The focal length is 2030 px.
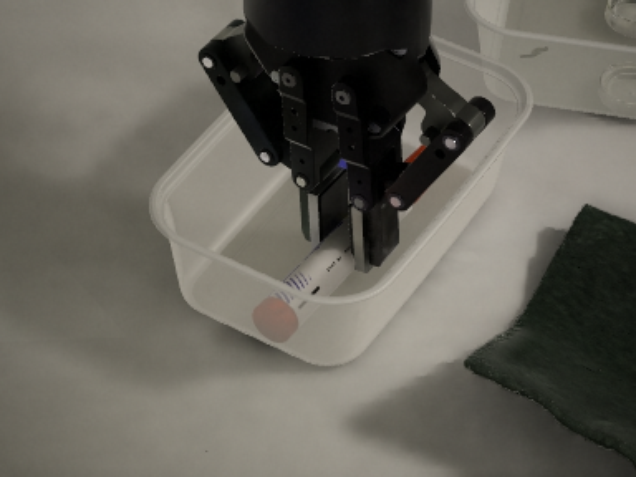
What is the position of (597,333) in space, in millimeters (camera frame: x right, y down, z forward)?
(117, 40, 849)

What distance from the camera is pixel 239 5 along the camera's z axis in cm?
101.2

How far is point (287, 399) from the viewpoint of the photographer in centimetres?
82.4

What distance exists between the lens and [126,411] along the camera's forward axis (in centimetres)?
81.6

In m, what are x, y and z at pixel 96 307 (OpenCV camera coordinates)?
(-0.093, 0.029, 0.858)

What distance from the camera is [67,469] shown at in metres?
0.794

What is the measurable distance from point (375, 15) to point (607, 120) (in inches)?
9.12

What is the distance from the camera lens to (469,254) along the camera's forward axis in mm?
889

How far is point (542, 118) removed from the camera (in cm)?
95.7

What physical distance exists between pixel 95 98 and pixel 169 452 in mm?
221

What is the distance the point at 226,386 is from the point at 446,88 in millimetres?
152

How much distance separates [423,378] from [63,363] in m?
0.148

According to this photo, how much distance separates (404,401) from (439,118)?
0.387ft

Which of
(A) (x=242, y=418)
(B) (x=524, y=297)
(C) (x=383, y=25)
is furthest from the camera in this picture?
(B) (x=524, y=297)

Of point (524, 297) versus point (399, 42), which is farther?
point (524, 297)

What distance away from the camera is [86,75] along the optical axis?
968mm

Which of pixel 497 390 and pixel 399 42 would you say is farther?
pixel 497 390

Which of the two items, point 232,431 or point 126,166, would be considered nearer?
point 232,431

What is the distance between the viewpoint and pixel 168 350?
2.760 ft

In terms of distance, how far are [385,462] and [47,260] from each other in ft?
0.590

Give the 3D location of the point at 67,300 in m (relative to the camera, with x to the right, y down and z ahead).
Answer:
(-0.106, 0.026, 0.860)

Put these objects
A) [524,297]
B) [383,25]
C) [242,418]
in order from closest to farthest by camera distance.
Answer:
[383,25], [242,418], [524,297]

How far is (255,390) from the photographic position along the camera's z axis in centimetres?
82.7
